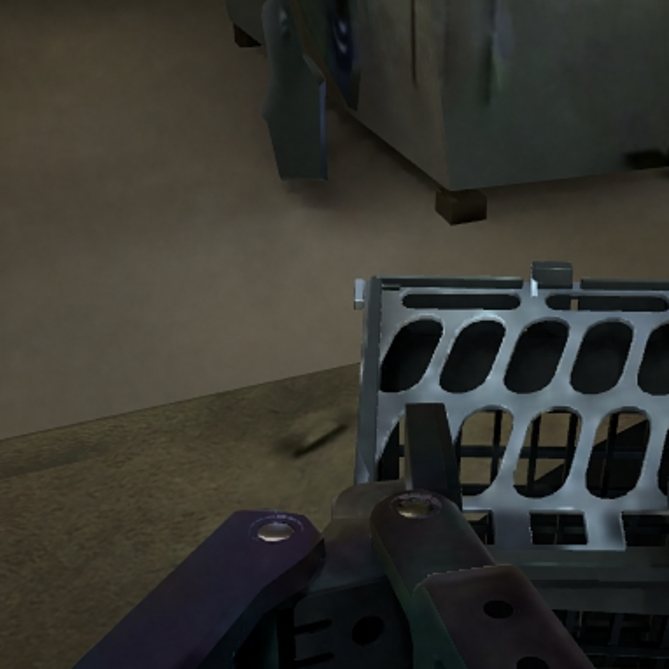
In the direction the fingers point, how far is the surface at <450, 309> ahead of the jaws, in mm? 76 mm.
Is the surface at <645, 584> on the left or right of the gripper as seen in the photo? Right.
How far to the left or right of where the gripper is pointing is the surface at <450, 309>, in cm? Left 1.5 cm.
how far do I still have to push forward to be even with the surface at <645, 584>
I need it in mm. 14 mm.
